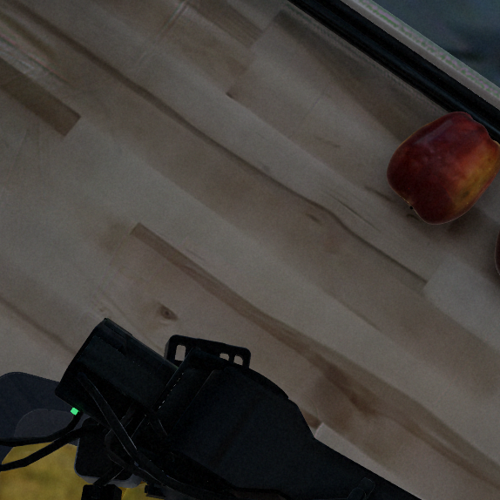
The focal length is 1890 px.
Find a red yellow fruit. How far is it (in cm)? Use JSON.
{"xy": [448, 172], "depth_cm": 147.5}
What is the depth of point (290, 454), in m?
1.084
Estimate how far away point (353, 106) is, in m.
1.567
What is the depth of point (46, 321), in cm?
154.3
